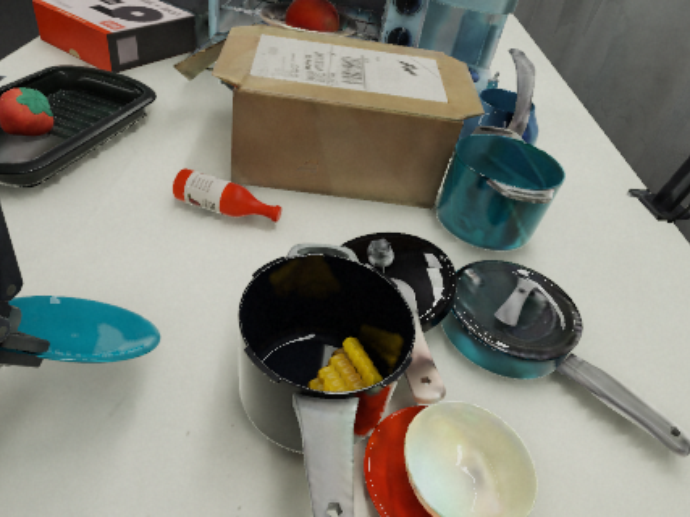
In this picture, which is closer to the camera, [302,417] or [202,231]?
[302,417]

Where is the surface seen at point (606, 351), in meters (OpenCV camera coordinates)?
(0.233, 0.083, 0.447)

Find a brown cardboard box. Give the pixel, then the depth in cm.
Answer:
(290, 94), 47.8 cm

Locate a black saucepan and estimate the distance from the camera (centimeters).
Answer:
(291, 320), 38.7 centimeters

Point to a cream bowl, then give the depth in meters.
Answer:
(467, 464), 0.336 meters

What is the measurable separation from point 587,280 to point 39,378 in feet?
1.64

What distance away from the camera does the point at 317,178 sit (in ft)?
1.77

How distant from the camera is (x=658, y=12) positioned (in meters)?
1.12

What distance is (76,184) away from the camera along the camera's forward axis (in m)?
0.50

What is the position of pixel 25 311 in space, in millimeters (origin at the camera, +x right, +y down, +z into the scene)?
(-199, 33, 303)

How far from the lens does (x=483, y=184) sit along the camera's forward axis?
1.580 feet

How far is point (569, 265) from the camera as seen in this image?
0.53m

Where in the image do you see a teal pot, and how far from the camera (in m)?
[500, 209], 0.488 m

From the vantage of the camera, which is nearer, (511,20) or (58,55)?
(58,55)

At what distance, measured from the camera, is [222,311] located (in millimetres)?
408

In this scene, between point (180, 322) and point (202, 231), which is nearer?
point (180, 322)

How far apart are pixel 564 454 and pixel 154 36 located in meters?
0.74

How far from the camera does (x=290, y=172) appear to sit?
53.5 centimetres

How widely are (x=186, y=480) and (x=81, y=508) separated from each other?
5.8 centimetres

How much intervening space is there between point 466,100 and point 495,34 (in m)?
0.35

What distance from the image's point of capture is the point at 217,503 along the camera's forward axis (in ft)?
0.97
